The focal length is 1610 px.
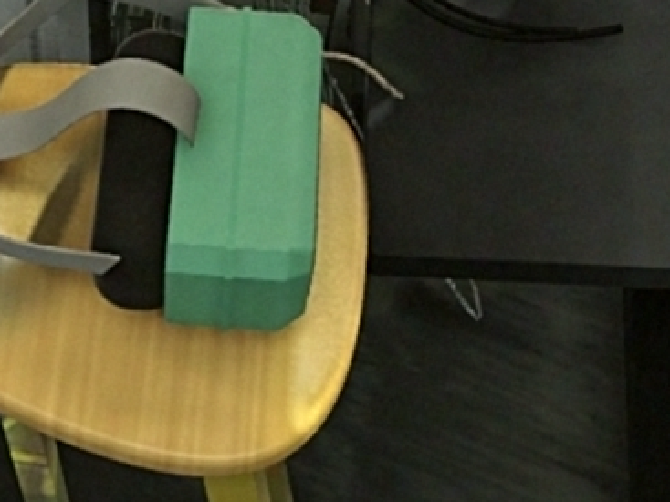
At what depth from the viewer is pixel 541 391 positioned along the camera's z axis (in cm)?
173.8

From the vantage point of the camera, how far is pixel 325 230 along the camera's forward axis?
880mm

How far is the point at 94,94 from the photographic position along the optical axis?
31.18 inches

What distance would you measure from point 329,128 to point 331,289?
4.03 inches

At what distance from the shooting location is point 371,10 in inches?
41.47

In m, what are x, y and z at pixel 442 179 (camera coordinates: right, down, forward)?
(0.065, -0.044, 0.991)

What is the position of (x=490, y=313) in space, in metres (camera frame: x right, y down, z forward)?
(0.166, 0.066, 1.777)

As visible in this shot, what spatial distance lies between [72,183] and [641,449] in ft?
2.882

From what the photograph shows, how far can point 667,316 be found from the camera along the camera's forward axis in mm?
1682

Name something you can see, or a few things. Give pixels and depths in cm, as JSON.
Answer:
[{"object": "headset", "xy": [221, 177], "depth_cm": 79.8}]

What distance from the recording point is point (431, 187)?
98.7 cm

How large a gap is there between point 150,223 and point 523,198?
0.282m

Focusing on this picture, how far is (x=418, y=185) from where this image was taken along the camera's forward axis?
98.7 cm

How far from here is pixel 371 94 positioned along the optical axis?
1.017 metres
